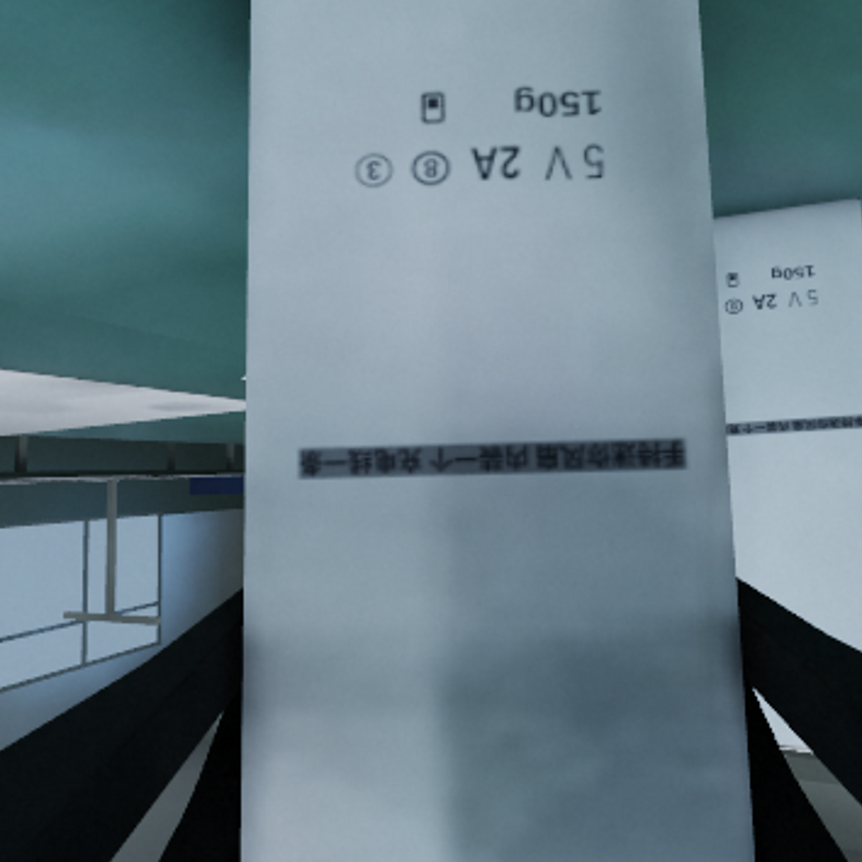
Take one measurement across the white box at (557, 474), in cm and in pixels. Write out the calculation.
Real size ≈ 6.7 cm
Opposite edges: (246, 474), (729, 474)
Apparent size = 729 − 246 = 483 px
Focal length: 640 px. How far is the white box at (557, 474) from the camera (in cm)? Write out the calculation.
Depth = focal length × real size / apparent size = 640 × 6.7 / 483 = 8.9 cm
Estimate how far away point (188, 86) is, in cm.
14.0
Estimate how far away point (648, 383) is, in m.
0.089
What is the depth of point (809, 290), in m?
0.214
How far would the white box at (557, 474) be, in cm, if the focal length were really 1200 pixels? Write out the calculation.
Depth = focal length × real size / apparent size = 1200 × 6.7 / 483 = 16.6 cm
